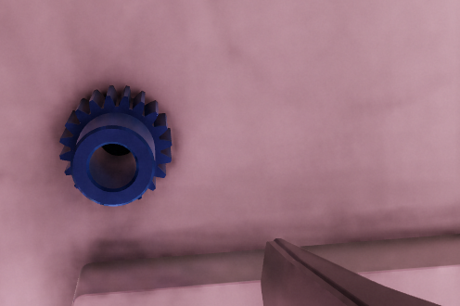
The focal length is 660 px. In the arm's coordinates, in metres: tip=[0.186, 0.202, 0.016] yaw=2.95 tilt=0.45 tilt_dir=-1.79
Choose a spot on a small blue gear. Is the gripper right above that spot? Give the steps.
Small blue gear: at (88, 169)
Where the gripper would land: (128, 192)
Offset right in the picture ≈ -0.006 m
Offset up in the picture ≈ 0.012 m
Picture right, in the arm's axes = (cos(yaw), sin(yaw)) = (cos(2.95), sin(2.95)) = (-0.982, 0.190)
Picture up, in the arm's axes = (-sin(yaw), cos(yaw)) = (-0.190, -0.982)
Move = offset right · picture right + offset up · picture up = -0.006 · (-0.982, 0.190) + 0.012 · (-0.190, -0.982) = (0.004, -0.013) m
Target = tip + move = (0.186, 0.202) + (0.004, -0.013) = (0.190, 0.189) m
Length of the move = √(0.004² + (-0.013)²) = 0.014 m
Lined up (within 0.02 m)? 0.014 < 0.02, so yes
